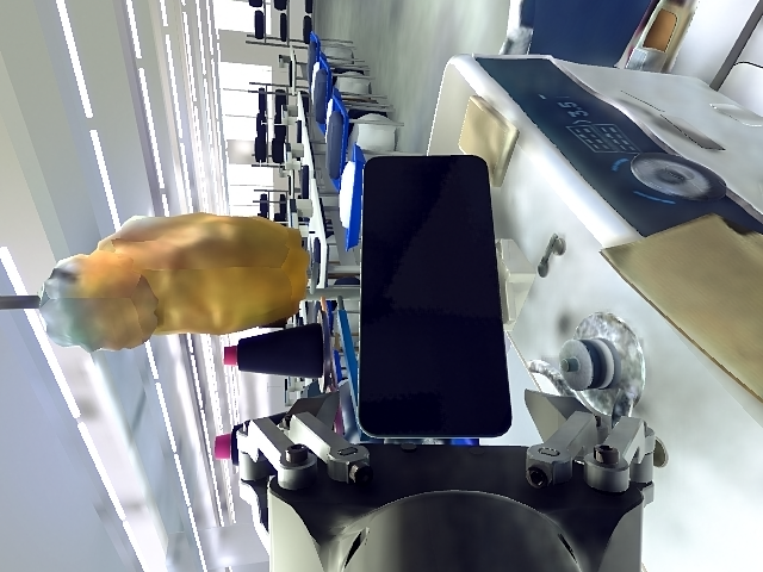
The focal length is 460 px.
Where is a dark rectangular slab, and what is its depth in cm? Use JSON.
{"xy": [426, 335], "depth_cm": 23.5}
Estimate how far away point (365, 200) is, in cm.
26.6
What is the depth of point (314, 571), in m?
0.103
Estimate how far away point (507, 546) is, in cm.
7.3
